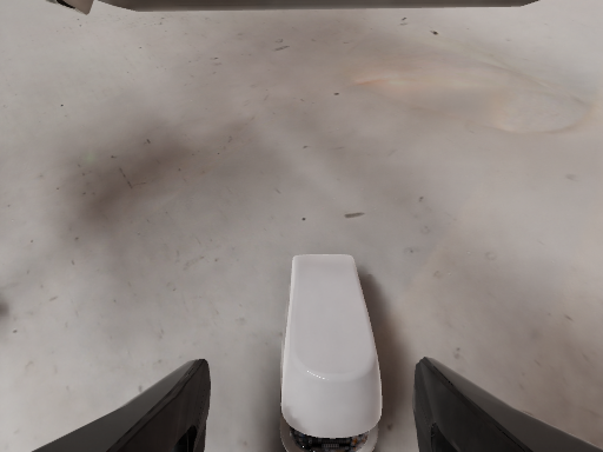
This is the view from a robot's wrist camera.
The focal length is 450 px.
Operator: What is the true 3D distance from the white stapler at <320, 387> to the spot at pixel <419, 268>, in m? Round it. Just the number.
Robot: 0.08
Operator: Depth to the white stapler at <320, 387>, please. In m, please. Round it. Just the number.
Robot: 0.10
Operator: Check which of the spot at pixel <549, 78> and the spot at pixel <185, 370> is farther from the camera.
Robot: spot at pixel <549, 78>
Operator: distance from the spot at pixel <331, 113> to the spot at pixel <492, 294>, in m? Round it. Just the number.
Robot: 0.13
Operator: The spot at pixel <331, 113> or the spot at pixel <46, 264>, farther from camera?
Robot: spot at pixel <331, 113>
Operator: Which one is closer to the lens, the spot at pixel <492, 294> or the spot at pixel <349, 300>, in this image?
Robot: spot at pixel <349, 300>
